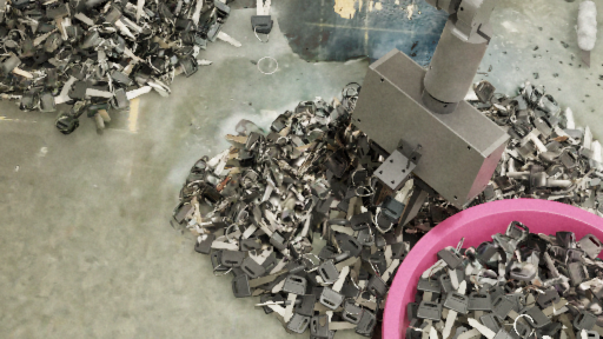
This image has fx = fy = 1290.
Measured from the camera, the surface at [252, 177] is 5.0 ft away.
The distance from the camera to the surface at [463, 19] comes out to 3.8 ft.
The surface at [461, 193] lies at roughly 4.1 ft from the camera.
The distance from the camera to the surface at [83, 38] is 5.1 ft.
